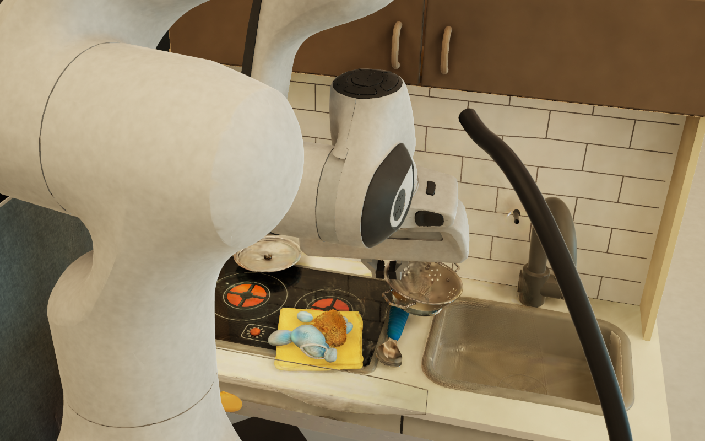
Depth-wise, of the point at (211, 254) and the point at (262, 59), the nearer is the point at (211, 254).
Measured from the camera, the closer of the point at (367, 245) and the silver strainer near (430, 301) is the point at (367, 245).
Of the point at (23, 274) and the point at (537, 399), nearest the camera position is the point at (537, 399).
The difference in camera distance, the blue handled metal utensil near (388, 349) minus the point at (146, 19), is 46.1 centimetres.
